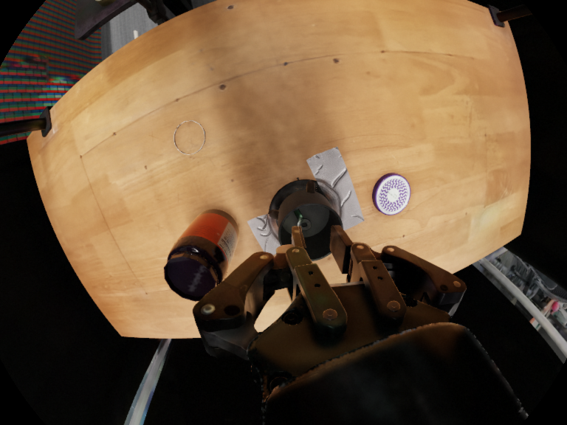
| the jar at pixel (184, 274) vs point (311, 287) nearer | point (311, 287) |
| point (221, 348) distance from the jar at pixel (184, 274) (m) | 0.157 |
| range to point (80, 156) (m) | 0.274 |
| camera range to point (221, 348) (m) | 0.079 |
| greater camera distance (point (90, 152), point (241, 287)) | point (90, 152) |
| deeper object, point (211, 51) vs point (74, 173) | point (74, 173) |
